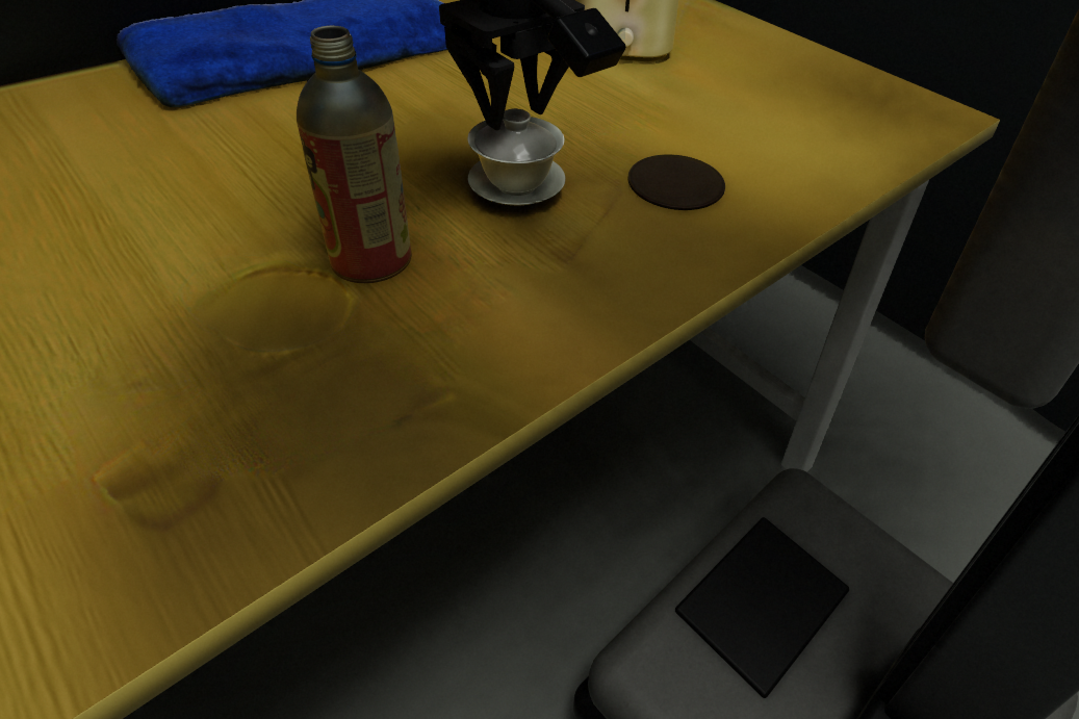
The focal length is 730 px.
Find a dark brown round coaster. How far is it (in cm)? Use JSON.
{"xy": [672, 187], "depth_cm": 72.7}
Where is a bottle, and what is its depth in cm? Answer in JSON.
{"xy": [327, 118], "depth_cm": 49.6}
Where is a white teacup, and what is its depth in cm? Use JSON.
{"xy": [516, 172], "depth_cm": 65.0}
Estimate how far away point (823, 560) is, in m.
1.03
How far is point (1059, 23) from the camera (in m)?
1.17
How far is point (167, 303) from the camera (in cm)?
55.2
